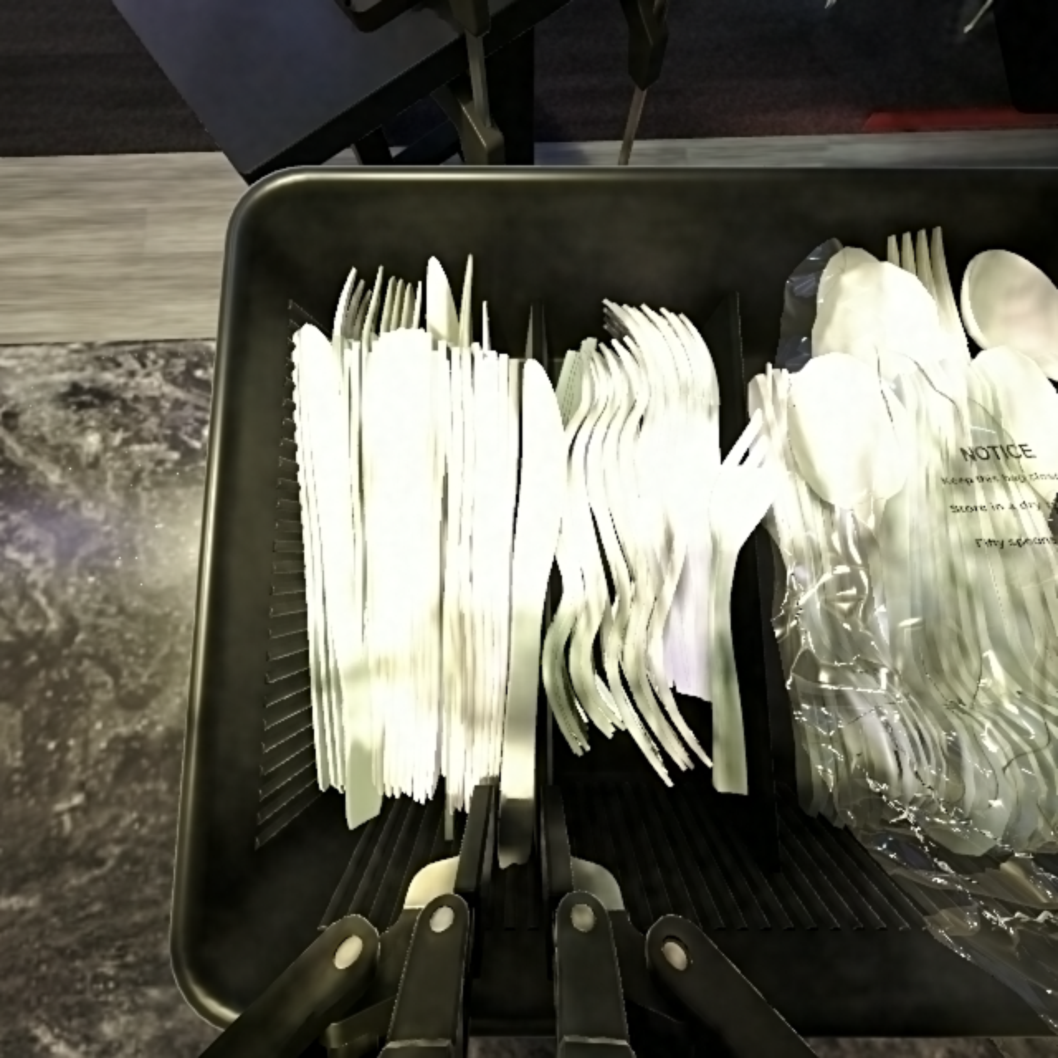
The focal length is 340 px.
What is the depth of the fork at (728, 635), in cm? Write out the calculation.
True span ~ 12.6 cm
Edges: (718, 791), (741, 436)
Span in pixels = sqrt((741 - 718)**2 + (791 - 436)**2) = 356 px
Depth = focal length * true span / span in pixels = 340 * 12.6 / 356 = 12.0 cm
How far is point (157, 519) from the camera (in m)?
0.17
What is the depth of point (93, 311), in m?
1.01
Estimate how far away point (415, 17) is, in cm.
25.5
